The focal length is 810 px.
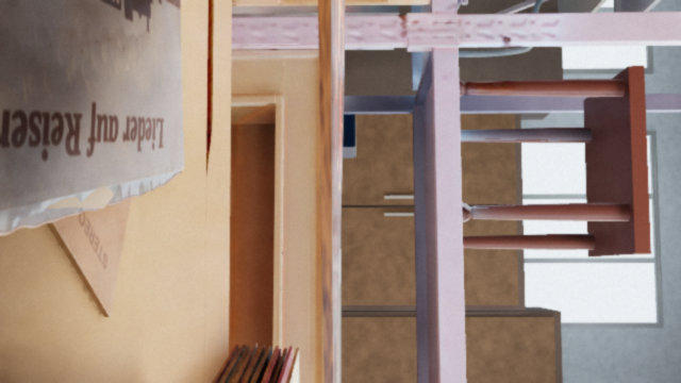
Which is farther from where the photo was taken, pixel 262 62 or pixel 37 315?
pixel 262 62

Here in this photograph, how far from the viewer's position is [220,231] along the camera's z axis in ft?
2.295

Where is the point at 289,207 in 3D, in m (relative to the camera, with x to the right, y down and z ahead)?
(-0.113, 0.037, 1.825)

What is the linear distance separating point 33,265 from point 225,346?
1.420 feet

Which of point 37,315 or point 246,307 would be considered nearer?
point 37,315

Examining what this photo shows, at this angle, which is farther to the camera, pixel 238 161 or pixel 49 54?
pixel 238 161

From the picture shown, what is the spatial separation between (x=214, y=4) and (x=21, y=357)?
0.439 meters

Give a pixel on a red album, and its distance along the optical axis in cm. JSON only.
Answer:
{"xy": [280, 380], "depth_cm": 63.1}

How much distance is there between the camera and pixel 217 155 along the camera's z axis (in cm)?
68.6

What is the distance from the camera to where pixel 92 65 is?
0.332 meters

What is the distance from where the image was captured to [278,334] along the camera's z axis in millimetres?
1771

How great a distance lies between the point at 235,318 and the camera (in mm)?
1980

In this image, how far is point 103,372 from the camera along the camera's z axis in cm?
38.1

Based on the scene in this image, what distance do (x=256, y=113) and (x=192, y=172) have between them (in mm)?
1374

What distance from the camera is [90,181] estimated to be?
33.0cm

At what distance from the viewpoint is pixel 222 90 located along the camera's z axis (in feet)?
2.340

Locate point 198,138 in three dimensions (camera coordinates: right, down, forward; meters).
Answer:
(-0.105, -0.039, 0.605)

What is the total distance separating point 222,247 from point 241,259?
1304mm
